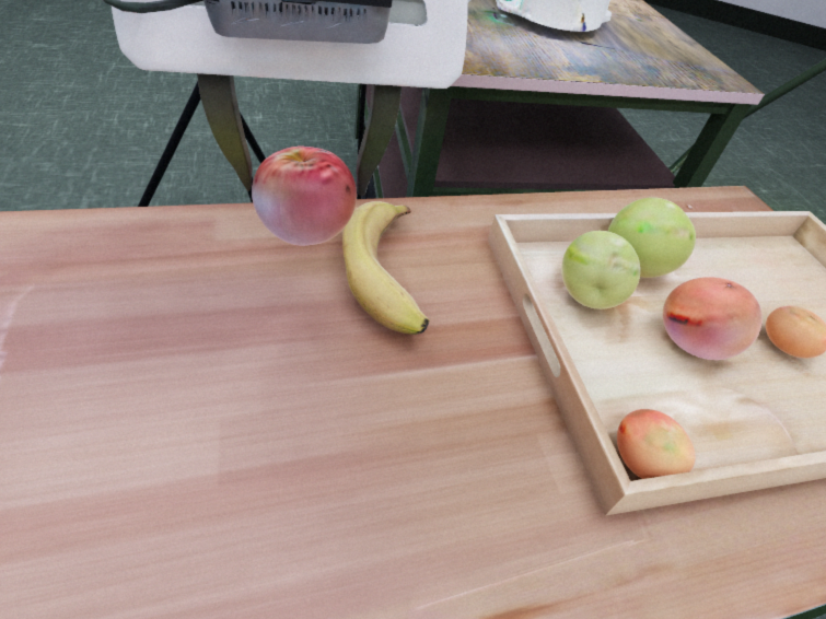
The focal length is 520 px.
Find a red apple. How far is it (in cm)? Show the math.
Location: (302, 199)
Opposite edges: (251, 196), (356, 196)
Span in pixels = 356 - 251 = 105 px
Real span ~ 7.5 cm
Depth = focal length * real span / span in pixels = 520 * 7.5 / 105 = 37.1 cm
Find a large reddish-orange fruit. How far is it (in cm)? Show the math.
Location: (730, 308)
Opposite edges: (712, 276), (712, 359)
Span in pixels = 359 - 276 = 83 px
Real span ~ 7.2 cm
Depth = focal length * real span / span in pixels = 520 * 7.2 / 83 = 45.1 cm
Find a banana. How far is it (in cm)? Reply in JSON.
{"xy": [394, 306], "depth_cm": 43.2}
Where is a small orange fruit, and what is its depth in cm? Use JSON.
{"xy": [795, 327], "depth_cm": 47.5}
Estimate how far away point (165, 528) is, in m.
0.316
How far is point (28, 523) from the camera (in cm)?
30.8
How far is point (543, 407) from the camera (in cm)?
42.0
